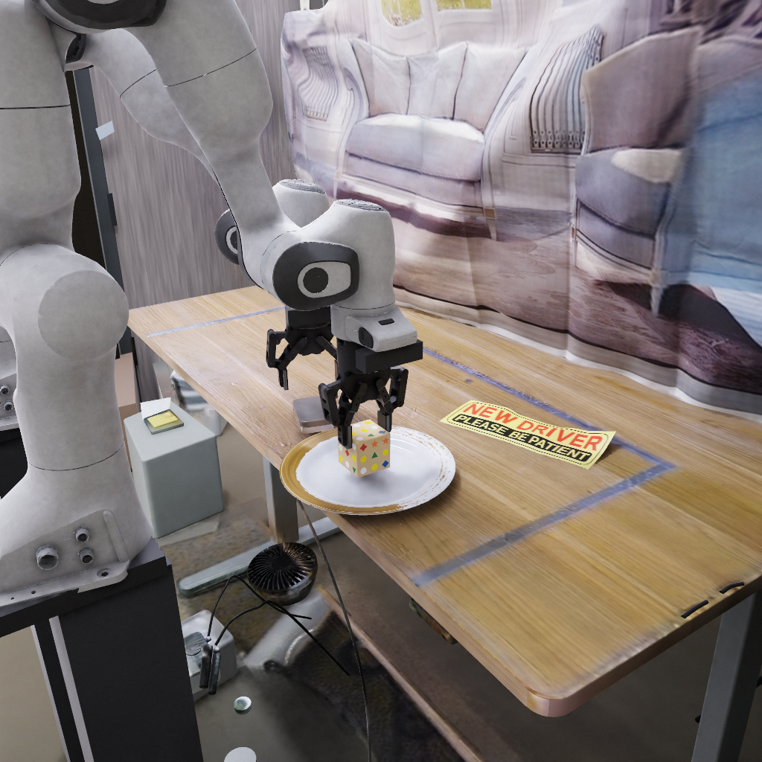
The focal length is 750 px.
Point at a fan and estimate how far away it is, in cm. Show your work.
Location: (272, 581)
Endpoints: (252, 560), (314, 583)
Apparent size = √((314 - 252)² + (583 - 560)²) = 66 px
Physical size ≈ 20.1 cm
Depth = focal length · physical size / apparent size = 750 · 20.1 / 66 = 228.4 cm
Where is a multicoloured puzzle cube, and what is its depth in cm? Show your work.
Location: (364, 435)
Endpoints: (364, 421), (364, 475)
Apparent size = 475 - 421 = 54 px
Physical size ≈ 8.4 cm
Depth = focal length · physical size / apparent size = 750 · 8.4 / 54 = 116.7 cm
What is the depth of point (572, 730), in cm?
175.1
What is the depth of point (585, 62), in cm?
124.8
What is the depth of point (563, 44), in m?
1.318
